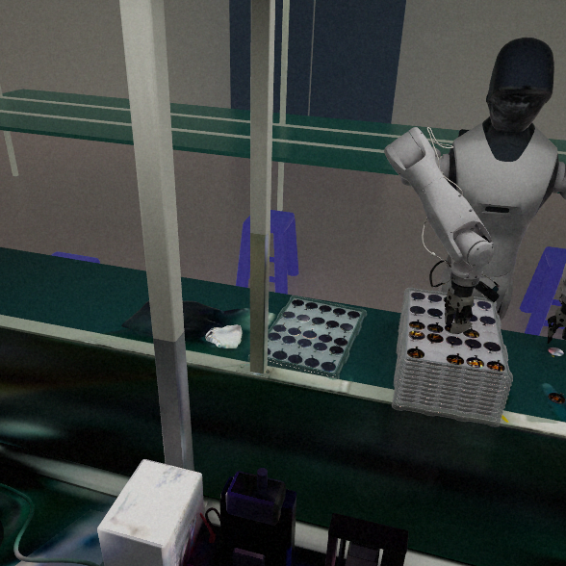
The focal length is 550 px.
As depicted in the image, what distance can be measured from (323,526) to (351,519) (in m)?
0.23

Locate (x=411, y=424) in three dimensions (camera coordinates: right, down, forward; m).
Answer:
(0.340, 0.373, 1.440)

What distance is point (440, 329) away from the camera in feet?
5.09

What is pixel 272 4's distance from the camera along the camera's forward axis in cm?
115.0

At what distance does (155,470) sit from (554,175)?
4.499 ft

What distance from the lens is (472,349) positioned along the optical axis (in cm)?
146.5

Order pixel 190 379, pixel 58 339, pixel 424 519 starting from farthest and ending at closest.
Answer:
1. pixel 58 339
2. pixel 190 379
3. pixel 424 519

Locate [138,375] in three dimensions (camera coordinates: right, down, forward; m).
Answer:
(-0.417, 0.268, 1.584)

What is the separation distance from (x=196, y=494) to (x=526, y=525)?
2.339 ft

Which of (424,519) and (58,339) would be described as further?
(58,339)

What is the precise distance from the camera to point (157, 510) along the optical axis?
3.197 feet

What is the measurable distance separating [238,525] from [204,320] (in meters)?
0.92

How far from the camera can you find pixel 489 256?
1.39m

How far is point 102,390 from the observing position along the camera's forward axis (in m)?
1.52

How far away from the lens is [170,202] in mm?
855

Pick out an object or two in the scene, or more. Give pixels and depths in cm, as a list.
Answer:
- crumpled white cloth [226, 334]: 174.6 cm
- white box [156, 534]: 93.3 cm
- clear tray [351, 334]: 178.0 cm

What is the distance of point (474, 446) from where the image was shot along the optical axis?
54.17 inches

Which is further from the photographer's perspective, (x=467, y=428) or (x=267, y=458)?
(x=467, y=428)
